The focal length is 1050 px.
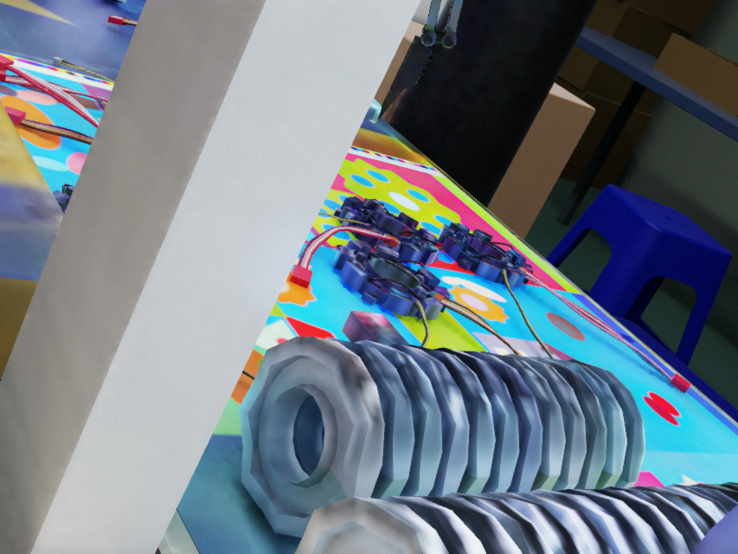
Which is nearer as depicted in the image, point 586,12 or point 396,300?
point 396,300

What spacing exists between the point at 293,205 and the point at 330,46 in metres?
0.040

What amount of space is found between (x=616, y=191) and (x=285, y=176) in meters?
2.433

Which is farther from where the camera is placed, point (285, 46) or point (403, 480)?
point (403, 480)

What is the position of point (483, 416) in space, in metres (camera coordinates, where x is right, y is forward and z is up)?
(0.036, 0.336, -0.044)

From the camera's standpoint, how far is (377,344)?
0.338 meters

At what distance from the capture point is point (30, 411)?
283 millimetres

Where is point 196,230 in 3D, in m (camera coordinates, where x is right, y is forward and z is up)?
(-0.039, 0.241, 0.011)

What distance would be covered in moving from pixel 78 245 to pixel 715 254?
94.48 inches

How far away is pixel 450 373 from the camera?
1.118ft

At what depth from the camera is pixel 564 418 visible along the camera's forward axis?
368mm

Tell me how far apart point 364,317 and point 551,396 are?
0.075 meters

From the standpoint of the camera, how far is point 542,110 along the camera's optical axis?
1.889m

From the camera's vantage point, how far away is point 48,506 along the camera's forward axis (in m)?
0.267

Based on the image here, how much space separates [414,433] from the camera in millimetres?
318

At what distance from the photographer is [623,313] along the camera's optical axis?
2.482 m

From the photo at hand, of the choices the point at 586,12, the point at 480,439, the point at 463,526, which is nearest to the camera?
the point at 463,526
